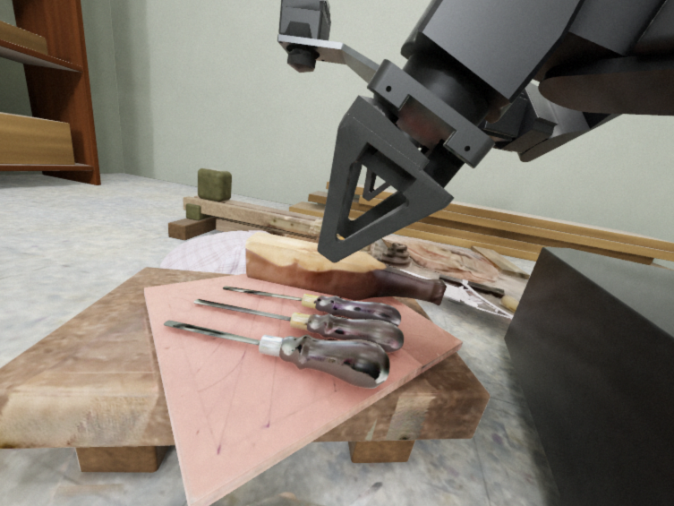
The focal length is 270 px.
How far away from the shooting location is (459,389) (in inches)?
11.57

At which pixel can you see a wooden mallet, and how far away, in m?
[361, 267], 0.386 m

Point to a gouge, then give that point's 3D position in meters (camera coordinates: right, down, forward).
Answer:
(374,334), at (0.040, 0.087, 0.291)

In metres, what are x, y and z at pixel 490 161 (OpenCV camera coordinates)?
(0.922, -0.550, 1.637)

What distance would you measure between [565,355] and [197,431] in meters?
0.43

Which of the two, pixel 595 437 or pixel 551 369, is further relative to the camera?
pixel 551 369

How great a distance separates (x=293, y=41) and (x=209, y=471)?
0.27 m

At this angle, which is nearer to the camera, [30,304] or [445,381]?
[445,381]

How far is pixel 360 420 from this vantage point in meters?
0.28

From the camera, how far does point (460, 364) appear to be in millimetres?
332

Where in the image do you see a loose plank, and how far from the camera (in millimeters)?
(510,269), 1176 millimeters

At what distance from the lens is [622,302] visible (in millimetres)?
286

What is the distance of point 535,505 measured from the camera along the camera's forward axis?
320mm

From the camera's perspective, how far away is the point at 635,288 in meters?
0.34

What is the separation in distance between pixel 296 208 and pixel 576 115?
1.28 m

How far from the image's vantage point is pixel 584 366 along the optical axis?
312mm

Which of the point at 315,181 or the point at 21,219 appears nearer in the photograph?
the point at 21,219

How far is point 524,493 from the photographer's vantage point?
33.0 cm

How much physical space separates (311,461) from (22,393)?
11.08 inches

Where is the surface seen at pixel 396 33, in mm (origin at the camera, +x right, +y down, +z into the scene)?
(331, -1234, 1521)
